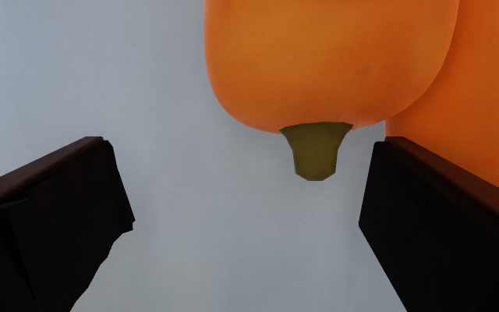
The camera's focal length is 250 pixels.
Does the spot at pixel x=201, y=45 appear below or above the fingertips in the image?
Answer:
above
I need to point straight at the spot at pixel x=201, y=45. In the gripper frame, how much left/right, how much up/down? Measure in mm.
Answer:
left: 16 and up: 34
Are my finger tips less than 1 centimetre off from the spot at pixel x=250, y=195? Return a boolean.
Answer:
false
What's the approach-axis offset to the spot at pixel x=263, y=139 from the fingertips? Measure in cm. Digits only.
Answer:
2.6
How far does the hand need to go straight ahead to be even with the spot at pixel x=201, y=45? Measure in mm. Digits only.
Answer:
40
